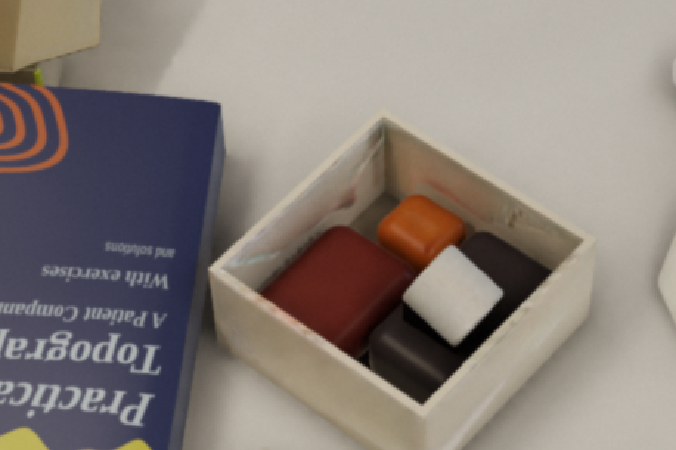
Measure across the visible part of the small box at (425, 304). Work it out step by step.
Actual size ≈ 14.5 cm
Opposite edges: (280, 202), (528, 377)
Apparent size = √((528 − 280)² + (377 − 202)²) = 304 px
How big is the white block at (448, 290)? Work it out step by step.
Actual size ≈ 3.4 cm
Opposite edges: (425, 269), (480, 321)
Apparent size = √((480 − 425)² + (321 − 269)²) = 76 px
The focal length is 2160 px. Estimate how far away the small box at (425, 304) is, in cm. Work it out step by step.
Distance = focal length × actual size ÷ apparent size = 2160 × 14.5 ÷ 304 = 103.0 cm
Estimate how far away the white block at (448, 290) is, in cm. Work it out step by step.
Distance = focal length × actual size ÷ apparent size = 2160 × 3.4 ÷ 76 = 96.6 cm
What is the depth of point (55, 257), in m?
1.048
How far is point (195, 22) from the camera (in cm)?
118.9
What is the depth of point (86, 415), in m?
0.995
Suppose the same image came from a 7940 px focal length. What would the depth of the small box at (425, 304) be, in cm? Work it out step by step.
Distance = focal length × actual size ÷ apparent size = 7940 × 14.5 ÷ 304 = 378.7 cm
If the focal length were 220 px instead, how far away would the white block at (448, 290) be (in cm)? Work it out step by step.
Distance = focal length × actual size ÷ apparent size = 220 × 3.4 ÷ 76 = 9.8 cm
